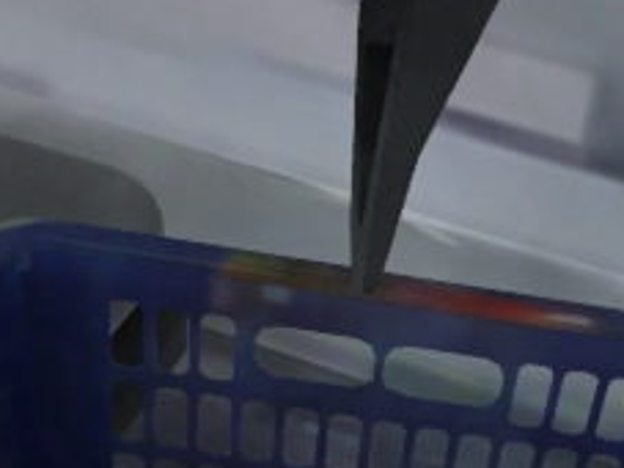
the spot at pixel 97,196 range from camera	67.1cm
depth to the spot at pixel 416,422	54.7cm
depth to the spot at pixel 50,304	54.3cm
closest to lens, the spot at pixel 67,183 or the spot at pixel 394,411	the spot at pixel 394,411
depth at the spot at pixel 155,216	69.2cm
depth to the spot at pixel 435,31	24.3cm
